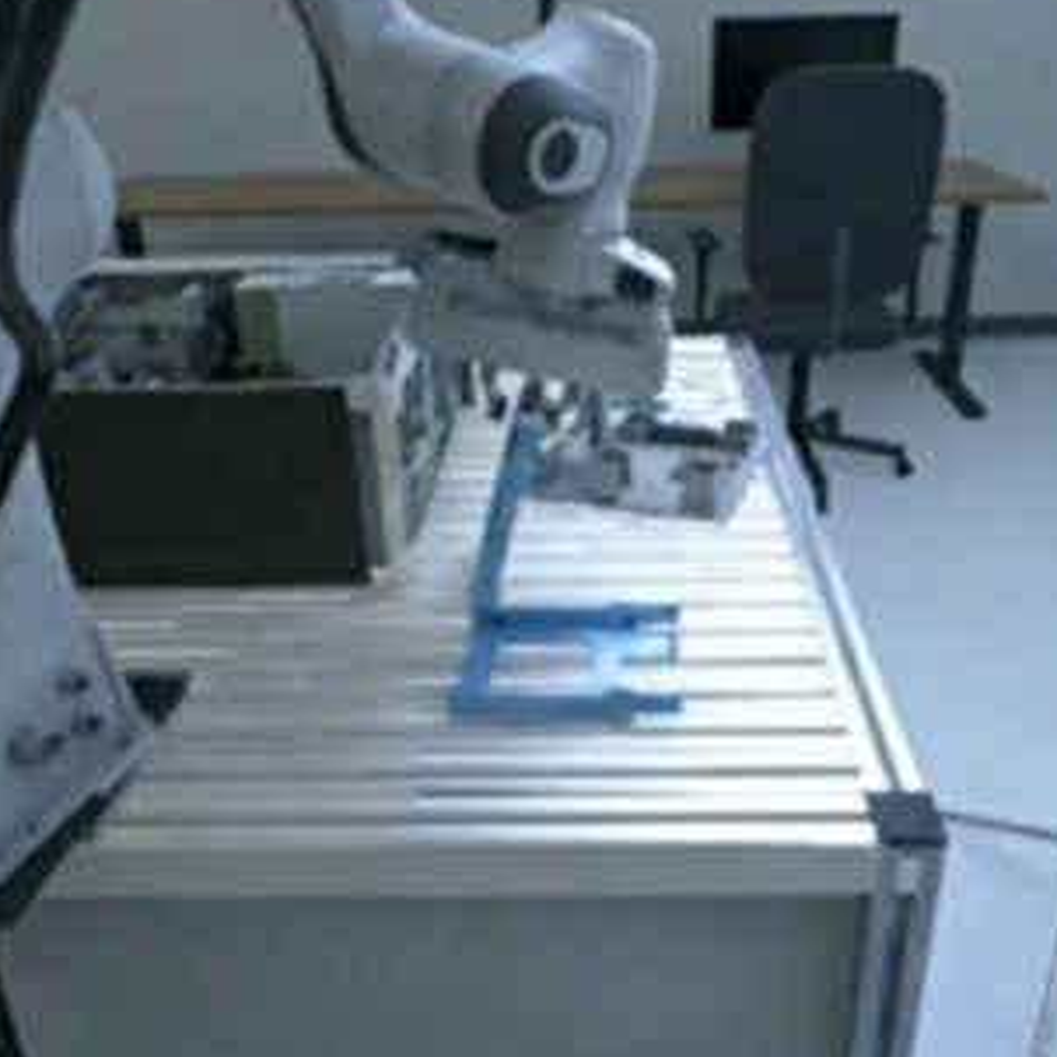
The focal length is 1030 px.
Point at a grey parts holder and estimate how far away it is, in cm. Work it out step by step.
Position in the image: (600, 453)
Endpoints: (553, 442), (751, 480)
Size in pixels = sqrt((751 - 553)^2 + (480 - 442)^2) = 202 px
Actual size ≈ 20.1 cm
Depth = focal length * actual size / size in pixels = 1030 * 20.1 / 202 = 102.5 cm
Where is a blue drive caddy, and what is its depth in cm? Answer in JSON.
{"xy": [530, 404], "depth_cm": 80.5}
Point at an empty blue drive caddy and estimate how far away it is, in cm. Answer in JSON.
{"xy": [614, 649], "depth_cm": 76.5}
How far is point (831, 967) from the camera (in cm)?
65.5
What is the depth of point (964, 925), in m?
1.548
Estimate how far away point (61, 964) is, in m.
0.664
